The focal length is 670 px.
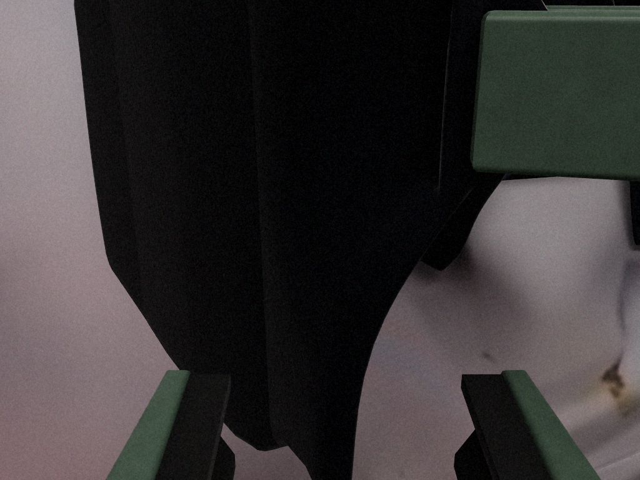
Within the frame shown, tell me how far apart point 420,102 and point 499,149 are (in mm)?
21

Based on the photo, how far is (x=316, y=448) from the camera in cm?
13.6

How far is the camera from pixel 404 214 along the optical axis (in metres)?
0.115

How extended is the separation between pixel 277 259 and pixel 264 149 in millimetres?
25

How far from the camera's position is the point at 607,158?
95 millimetres

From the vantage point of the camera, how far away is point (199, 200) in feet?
0.627

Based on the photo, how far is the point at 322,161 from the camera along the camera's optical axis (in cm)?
13.0

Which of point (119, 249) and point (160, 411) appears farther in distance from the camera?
point (119, 249)

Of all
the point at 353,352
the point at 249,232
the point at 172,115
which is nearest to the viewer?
the point at 353,352

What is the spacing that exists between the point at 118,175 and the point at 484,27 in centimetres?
20.0

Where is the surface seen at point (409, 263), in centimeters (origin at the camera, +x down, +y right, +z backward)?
(0.4, 1.5, -11.2)

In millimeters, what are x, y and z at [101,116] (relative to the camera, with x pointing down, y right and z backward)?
(-49, -87, -268)

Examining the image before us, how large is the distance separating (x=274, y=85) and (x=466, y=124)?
0.157ft

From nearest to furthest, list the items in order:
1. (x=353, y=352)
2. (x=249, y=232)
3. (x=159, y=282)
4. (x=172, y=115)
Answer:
(x=353, y=352) → (x=249, y=232) → (x=172, y=115) → (x=159, y=282)

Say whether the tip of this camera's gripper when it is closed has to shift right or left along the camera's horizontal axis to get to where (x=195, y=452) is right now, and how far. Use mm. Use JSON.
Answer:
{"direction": "left", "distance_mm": 24}

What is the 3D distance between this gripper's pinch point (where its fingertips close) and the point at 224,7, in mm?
95

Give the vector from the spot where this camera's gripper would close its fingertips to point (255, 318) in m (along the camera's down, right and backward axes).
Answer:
(-0.014, -0.021, -0.042)

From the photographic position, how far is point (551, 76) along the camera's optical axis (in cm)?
9.3

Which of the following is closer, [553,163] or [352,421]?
[553,163]

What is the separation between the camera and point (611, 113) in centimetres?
9.3

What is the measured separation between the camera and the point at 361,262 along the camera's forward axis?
11.9 centimetres

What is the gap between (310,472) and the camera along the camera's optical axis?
0.144 meters

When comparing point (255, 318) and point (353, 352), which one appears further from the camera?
point (255, 318)

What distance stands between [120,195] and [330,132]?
16.2 cm

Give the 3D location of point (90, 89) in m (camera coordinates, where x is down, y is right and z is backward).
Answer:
(-0.061, -0.093, -0.273)

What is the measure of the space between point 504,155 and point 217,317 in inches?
4.63

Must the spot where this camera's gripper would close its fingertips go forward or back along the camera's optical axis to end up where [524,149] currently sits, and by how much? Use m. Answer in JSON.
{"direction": "back", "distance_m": 0.033}
